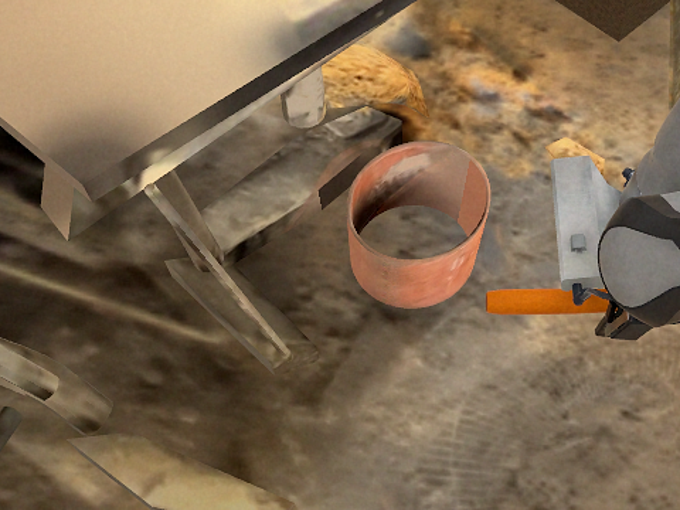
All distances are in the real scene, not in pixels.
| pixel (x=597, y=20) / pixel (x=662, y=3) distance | 9.2 cm. |
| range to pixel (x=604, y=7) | 120.9 cm. |
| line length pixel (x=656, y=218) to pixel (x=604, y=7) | 61.7 cm. |
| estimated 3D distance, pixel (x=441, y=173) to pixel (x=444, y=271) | 13.2 cm. |
